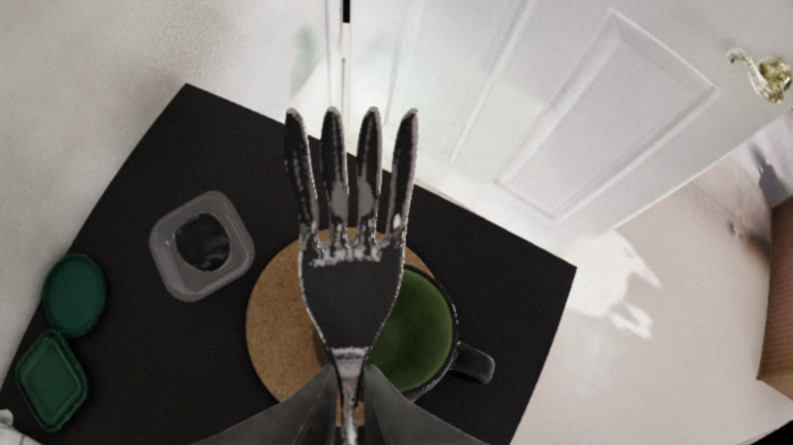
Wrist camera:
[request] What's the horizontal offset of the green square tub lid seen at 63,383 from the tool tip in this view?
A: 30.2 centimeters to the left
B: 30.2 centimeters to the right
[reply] A
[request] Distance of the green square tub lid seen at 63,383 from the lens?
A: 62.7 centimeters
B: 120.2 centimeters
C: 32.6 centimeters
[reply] C
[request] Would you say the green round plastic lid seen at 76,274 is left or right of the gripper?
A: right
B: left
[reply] B
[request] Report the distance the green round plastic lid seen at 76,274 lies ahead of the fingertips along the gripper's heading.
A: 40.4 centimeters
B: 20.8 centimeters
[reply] B
